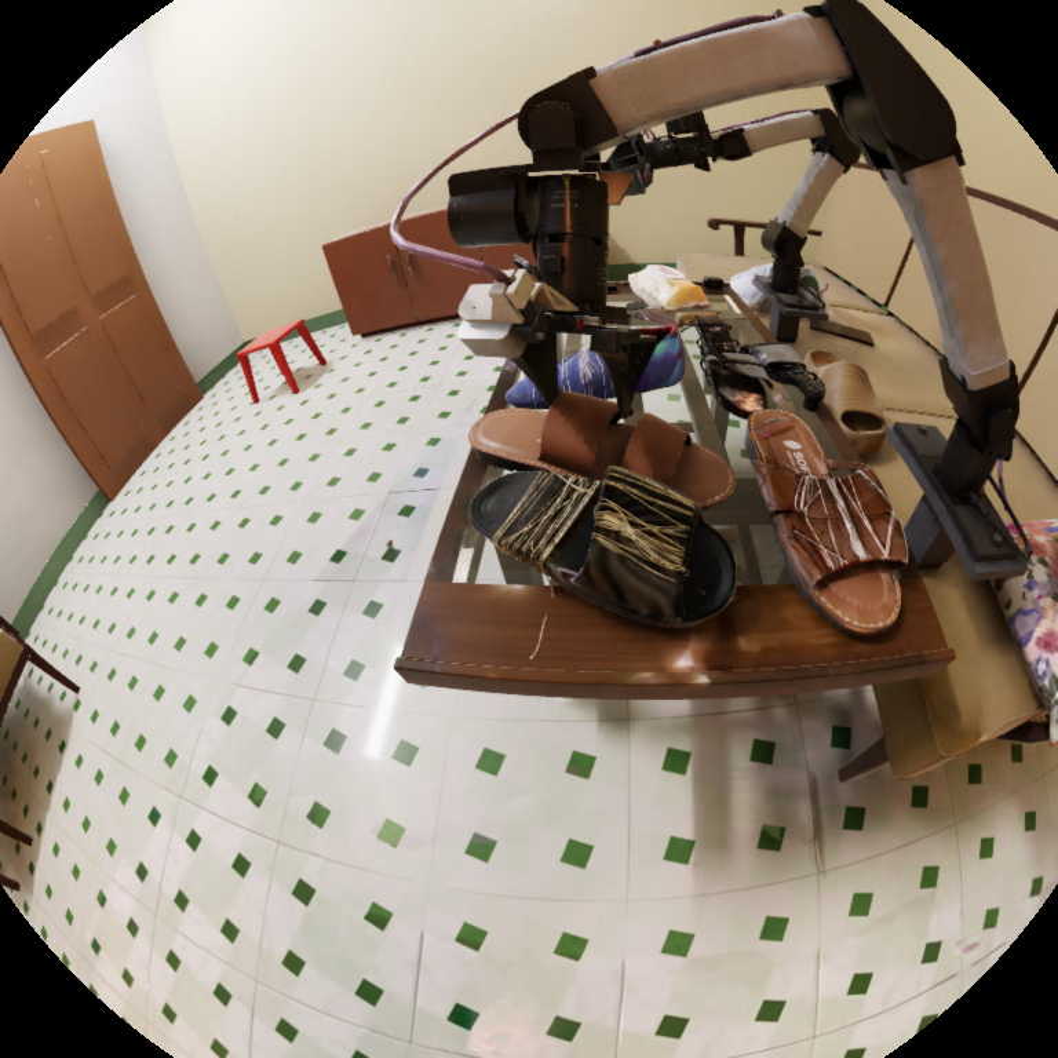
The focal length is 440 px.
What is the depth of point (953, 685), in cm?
28.1
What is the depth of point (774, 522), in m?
0.333
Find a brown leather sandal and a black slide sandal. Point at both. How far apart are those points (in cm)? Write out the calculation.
Brown leather sandal: pixel (864, 588), depth ≈ 27.3 cm
Black slide sandal: pixel (623, 568), depth ≈ 27.7 cm
Difference in the image plane ≈ 20.4 cm
Depth difference = 27.7 − 27.3 = 0.4 cm
Straight-line distance = √(difference in the image plane² + depth difference²) = √(20.4² + 0.4²) = 20.4 cm
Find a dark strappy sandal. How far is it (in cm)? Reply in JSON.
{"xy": [745, 386], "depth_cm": 48.4}
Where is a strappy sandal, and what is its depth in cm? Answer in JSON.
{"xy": [780, 372], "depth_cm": 49.6}
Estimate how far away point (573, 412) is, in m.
0.402
